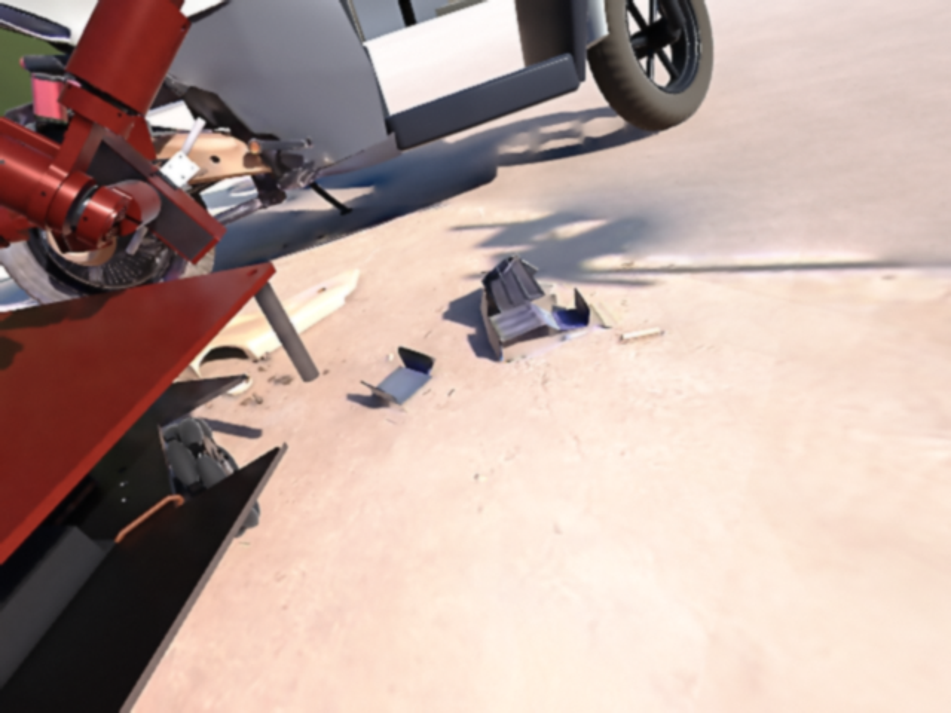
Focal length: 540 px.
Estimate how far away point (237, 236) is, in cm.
157.7
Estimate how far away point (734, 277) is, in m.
0.745
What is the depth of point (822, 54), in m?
1.399
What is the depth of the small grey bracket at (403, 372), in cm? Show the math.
Actual size ≈ 8.6 cm
Edge pixels: (379, 395), (424, 354)
Apparent size = √((424 - 379)² + (395 - 354)²) = 61 px
Distance = focal length · actual size / apparent size = 540 · 8.6 / 61 = 76.1 cm
